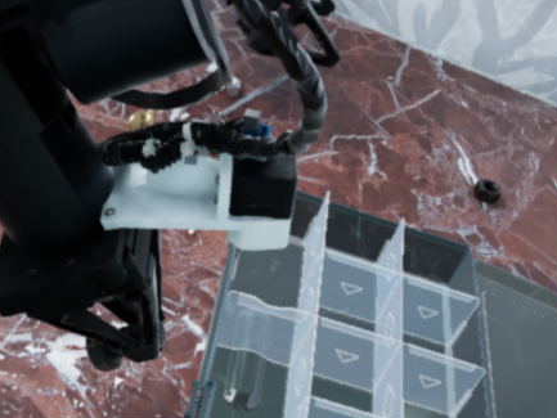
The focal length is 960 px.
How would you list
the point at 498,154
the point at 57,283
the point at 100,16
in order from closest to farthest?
the point at 100,16
the point at 57,283
the point at 498,154

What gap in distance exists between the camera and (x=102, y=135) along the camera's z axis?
828 mm

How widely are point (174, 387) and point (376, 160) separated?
0.379 meters

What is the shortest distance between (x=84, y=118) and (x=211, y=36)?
47.8 cm

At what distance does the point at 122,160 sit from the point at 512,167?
65.1 cm

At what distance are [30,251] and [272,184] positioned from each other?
0.119m

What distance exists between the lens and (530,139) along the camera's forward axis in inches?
42.35

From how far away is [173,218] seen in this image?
1.468ft

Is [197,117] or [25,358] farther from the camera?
[197,117]

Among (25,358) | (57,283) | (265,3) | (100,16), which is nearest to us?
(100,16)

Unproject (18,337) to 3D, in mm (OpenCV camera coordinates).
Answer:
(-170, 84, 633)

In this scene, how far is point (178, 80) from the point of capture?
93.4cm

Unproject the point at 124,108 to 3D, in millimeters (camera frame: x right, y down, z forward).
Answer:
(-138, -90, 869)

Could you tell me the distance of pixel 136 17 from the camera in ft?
1.270

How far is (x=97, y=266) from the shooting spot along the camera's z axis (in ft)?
1.408

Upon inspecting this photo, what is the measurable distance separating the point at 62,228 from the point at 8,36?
0.092 m

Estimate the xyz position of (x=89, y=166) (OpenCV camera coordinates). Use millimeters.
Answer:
(-86, -19, 443)

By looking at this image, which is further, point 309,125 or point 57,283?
point 57,283

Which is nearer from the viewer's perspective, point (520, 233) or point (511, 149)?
point (520, 233)

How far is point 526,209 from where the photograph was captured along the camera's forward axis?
0.960 metres

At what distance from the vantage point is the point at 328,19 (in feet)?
3.736

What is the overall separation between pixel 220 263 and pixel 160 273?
23.9cm

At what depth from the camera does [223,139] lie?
1.406 ft
